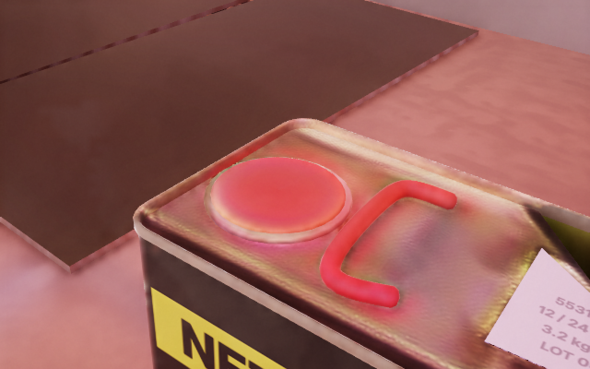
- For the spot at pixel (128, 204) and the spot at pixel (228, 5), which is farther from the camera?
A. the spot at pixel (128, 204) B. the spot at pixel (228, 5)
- B
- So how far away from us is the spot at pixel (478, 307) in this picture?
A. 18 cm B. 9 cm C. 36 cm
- A
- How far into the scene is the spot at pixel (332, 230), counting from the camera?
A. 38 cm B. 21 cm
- B
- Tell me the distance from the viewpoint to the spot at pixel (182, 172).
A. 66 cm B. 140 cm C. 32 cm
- A
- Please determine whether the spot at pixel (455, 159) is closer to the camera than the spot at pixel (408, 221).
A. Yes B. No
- B
